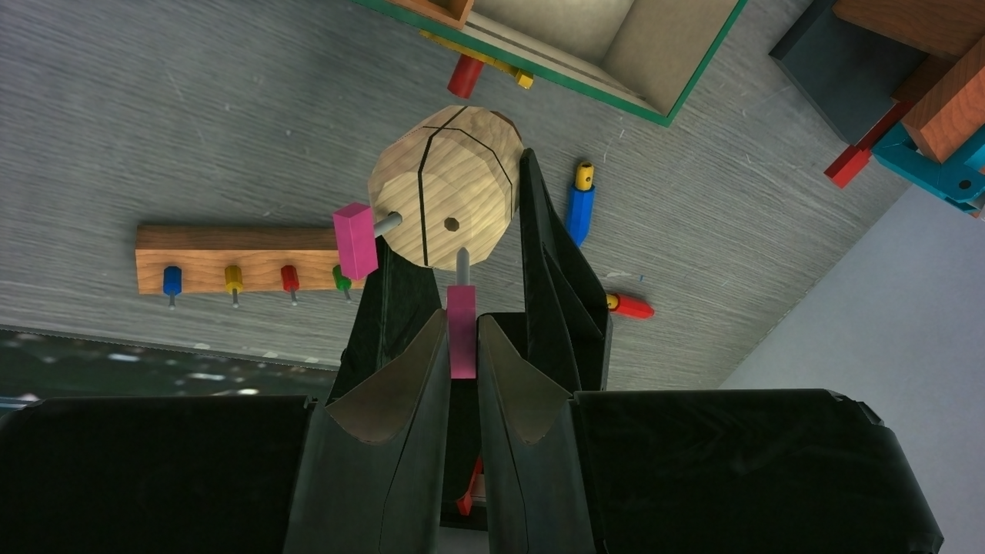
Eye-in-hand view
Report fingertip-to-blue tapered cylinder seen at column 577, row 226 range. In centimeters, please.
About 32.2cm.
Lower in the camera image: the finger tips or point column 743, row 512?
In the camera image, point column 743, row 512 appears lower than the finger tips.
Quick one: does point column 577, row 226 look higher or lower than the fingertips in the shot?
In the shot, point column 577, row 226 appears higher than the fingertips.
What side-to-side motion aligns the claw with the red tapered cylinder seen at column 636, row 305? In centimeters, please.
Estimate: 14.7cm to the right.
